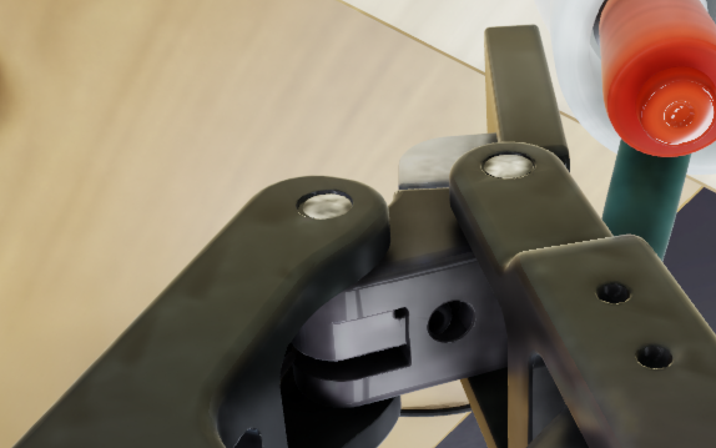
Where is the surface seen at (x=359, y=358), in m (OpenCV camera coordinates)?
(0.000, 0.014, 0.131)

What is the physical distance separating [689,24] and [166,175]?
0.315m

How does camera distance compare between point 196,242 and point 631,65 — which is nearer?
point 631,65

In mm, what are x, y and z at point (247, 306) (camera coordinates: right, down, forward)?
(-9, 7, 109)

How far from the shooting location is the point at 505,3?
30.5cm

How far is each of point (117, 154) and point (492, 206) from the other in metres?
0.350

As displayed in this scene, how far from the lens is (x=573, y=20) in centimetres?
18.7

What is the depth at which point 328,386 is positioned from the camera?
0.422ft

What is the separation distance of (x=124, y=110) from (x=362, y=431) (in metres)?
0.329

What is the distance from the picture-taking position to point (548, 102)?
0.145 m

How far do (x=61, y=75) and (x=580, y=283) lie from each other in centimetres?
35.6

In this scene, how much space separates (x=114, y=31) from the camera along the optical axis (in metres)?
0.420

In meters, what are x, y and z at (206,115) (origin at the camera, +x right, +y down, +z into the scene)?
(-0.052, -0.038, 0.443)

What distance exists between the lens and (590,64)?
0.651 ft

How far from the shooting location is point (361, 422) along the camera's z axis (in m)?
0.130

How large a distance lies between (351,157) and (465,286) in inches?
13.00

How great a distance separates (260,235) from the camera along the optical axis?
0.119 m

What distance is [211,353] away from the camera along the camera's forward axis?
4.08 inches

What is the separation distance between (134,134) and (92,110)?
1.6 cm
